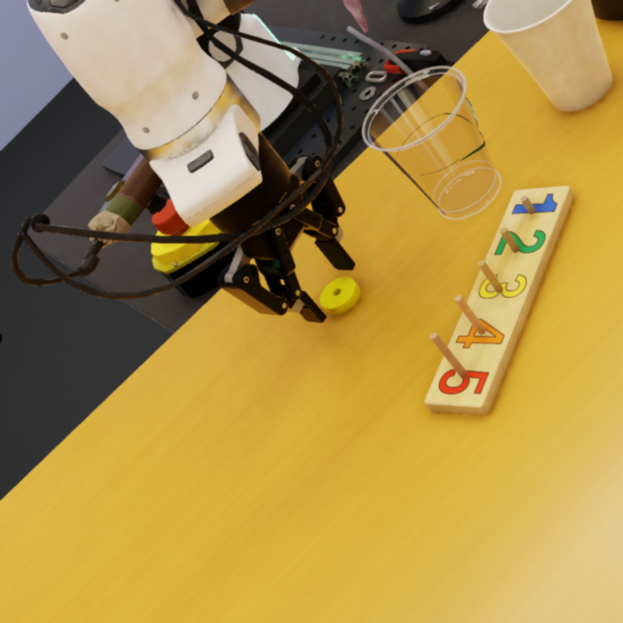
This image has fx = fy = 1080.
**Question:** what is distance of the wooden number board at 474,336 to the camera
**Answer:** Roughly 81.0 centimetres.

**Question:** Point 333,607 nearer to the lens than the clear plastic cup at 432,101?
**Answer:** yep

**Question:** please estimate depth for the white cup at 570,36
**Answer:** Close to 86.8 centimetres.

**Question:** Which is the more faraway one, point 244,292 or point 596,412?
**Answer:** Point 244,292 is the farther one.

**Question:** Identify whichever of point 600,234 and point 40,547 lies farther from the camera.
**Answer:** My answer is point 40,547.

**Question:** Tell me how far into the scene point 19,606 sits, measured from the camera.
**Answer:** Around 92.2 centimetres.

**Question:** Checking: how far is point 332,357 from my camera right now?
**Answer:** It's roughly 90.3 centimetres from the lens.

